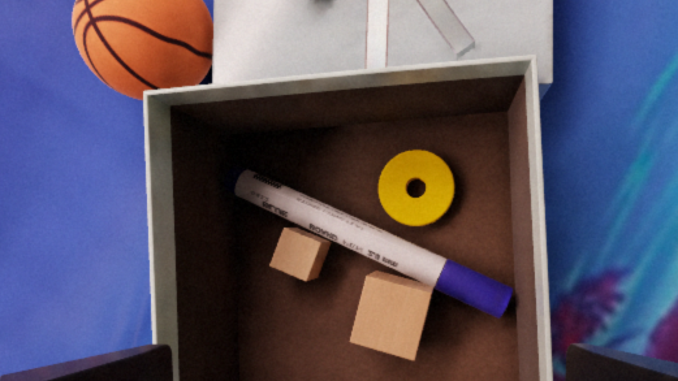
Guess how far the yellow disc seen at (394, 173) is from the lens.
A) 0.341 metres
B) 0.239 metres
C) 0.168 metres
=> B)
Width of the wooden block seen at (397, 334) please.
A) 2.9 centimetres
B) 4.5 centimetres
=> A)
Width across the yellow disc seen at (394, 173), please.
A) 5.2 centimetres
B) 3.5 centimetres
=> B)
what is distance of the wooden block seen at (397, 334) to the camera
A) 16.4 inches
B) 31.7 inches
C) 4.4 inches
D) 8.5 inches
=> D)
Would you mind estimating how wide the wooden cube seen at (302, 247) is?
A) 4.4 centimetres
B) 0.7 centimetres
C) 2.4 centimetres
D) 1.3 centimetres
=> C)
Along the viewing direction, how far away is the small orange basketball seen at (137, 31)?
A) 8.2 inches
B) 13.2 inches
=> A)
